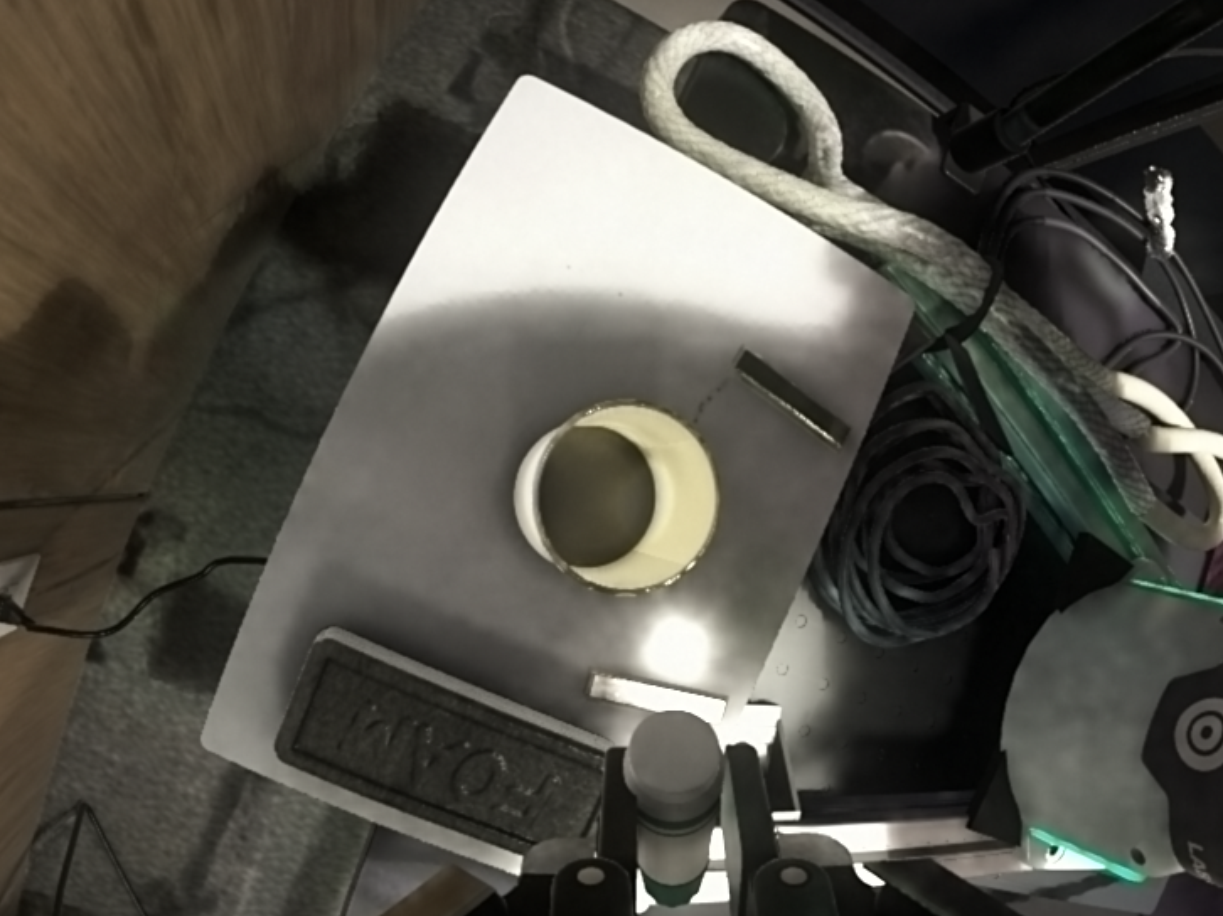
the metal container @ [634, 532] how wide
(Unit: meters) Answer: 0.062 meters
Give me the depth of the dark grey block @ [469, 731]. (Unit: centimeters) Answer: About 29.4 centimeters from the camera.
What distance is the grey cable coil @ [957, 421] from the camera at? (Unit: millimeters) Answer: Its depth is about 415 millimeters.
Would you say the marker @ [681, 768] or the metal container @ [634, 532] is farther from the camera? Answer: The metal container is more distant.
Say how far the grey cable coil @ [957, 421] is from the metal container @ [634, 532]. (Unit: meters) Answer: Roughly 0.199 meters.
